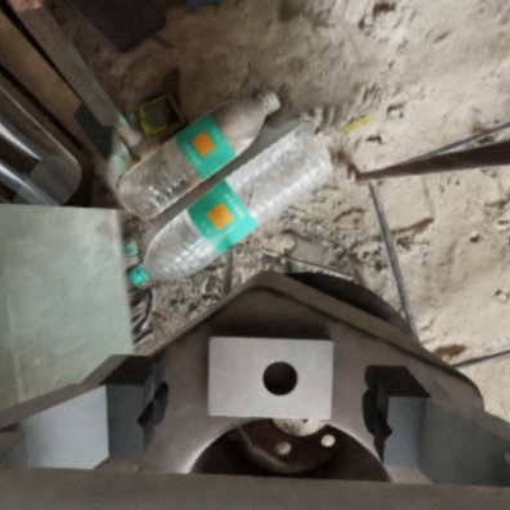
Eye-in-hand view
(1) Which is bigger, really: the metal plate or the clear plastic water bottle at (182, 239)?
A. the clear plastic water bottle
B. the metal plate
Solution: A
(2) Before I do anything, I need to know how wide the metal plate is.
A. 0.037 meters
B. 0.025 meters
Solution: B
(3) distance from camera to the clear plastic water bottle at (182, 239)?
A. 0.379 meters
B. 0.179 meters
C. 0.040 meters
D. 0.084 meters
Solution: A
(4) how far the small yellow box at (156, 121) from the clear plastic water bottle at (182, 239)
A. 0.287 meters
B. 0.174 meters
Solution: B
